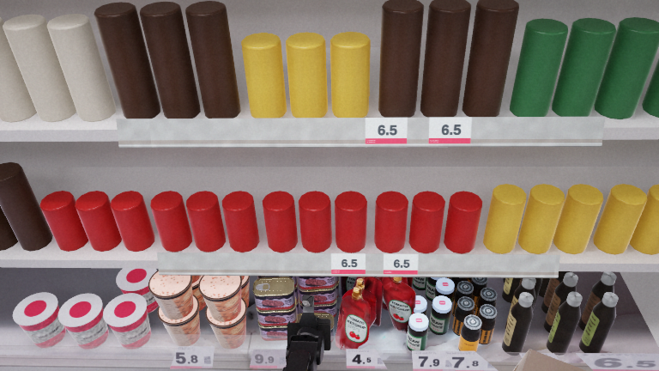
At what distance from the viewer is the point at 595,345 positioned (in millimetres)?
1313

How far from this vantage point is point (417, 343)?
1.332 meters

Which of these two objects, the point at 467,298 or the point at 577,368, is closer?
the point at 577,368

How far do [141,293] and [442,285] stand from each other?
0.777 m

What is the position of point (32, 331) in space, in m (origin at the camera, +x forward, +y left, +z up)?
(1.345, 0.731, -0.359)

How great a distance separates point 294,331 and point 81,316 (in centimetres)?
53.1

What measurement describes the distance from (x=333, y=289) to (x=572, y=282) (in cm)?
57.0

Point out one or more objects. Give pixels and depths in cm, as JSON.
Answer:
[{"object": "red ketchup pouch", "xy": [359, 332], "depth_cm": 131.7}, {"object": "yellow label bottle", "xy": [471, 339], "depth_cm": 130.6}]

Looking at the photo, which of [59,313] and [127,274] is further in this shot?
[127,274]

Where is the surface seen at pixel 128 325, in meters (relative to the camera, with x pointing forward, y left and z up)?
(1.321, 0.485, -0.338)

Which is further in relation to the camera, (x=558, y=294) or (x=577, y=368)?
(x=558, y=294)

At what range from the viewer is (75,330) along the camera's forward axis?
132.9 centimetres

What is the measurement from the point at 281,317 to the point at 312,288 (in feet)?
0.342

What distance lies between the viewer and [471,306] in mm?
1339

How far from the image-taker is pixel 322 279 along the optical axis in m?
1.352

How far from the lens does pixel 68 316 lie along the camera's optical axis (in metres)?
1.339

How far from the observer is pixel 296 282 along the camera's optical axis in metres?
1.379

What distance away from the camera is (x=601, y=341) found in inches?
51.26
